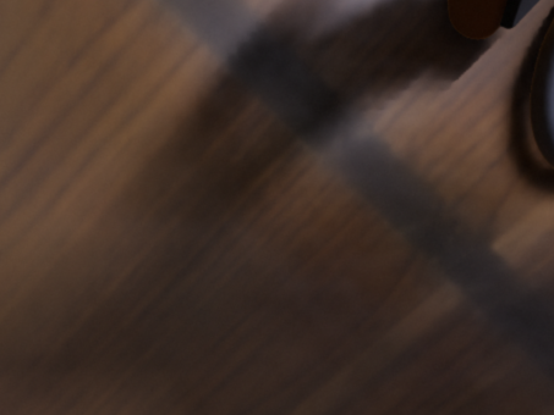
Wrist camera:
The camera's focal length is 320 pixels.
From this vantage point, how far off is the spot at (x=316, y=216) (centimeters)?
Roughly 12.1 centimeters.
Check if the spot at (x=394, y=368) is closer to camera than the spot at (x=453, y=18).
No.
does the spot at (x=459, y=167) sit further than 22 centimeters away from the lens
No.
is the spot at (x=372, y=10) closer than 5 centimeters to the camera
No.
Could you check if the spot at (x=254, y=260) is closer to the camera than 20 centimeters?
Yes.
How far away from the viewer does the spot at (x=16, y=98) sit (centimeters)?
Roughly 11.9 centimeters.
